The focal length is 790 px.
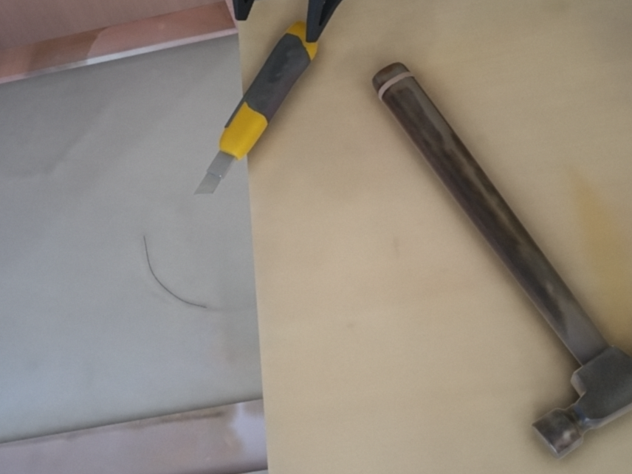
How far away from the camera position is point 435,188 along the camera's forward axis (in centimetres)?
60.5

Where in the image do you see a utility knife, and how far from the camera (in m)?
(261,110), 0.642 m

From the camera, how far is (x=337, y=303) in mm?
585

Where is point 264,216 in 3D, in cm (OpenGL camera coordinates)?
(-4.1, 1.6, -62.7)

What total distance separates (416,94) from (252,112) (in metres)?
0.132

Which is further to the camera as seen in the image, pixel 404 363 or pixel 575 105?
pixel 575 105

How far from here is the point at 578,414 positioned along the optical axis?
1.633ft

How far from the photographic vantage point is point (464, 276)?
0.572 m

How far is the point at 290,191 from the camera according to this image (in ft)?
2.070

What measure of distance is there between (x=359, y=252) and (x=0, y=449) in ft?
3.693

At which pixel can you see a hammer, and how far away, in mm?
(602, 368), 503 mm

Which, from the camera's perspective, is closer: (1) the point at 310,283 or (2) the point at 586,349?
(2) the point at 586,349

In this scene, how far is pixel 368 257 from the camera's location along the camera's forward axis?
23.39 inches

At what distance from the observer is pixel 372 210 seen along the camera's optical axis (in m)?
0.609

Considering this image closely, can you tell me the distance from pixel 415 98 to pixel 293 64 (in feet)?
0.362

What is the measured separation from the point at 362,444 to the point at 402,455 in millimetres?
27

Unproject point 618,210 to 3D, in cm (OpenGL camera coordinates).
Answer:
(21.5, 1.9, -56.7)

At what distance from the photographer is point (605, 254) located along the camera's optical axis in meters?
0.557

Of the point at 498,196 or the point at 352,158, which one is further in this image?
the point at 352,158
